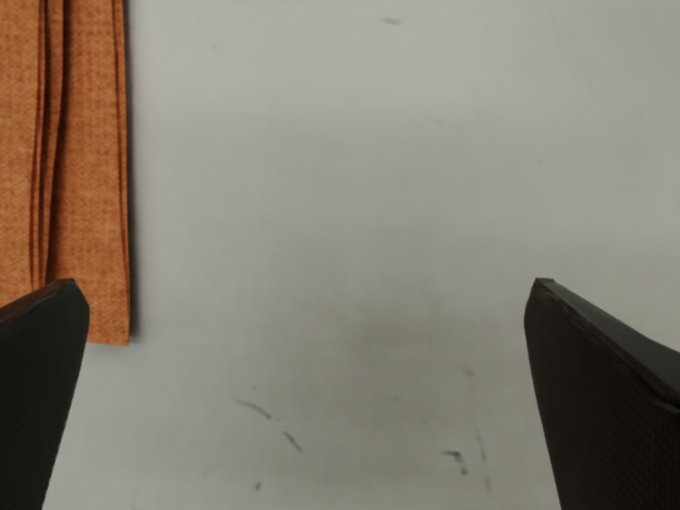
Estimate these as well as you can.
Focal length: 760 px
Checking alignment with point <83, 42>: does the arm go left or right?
left
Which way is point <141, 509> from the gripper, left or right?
left
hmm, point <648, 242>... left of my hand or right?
right
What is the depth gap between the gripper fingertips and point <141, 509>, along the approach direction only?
17 mm
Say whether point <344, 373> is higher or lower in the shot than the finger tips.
lower
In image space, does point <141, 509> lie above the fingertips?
no
